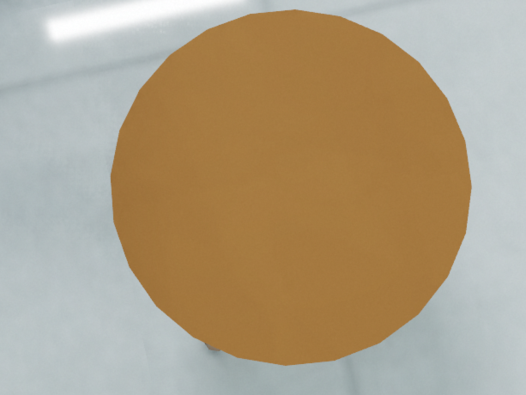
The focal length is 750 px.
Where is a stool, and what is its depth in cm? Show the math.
Position in the image: (300, 145)
Edges: (112, 205), (469, 169)
Apparent size = √((469 - 112)² + (205 - 169)²) = 359 px
Actual size ≈ 29.7 cm
Depth = focal length · actual size / apparent size = 750 · 29.7 / 359 = 62.0 cm
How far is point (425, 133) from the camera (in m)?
0.630
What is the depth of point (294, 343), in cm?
60.5
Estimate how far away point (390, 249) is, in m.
0.615
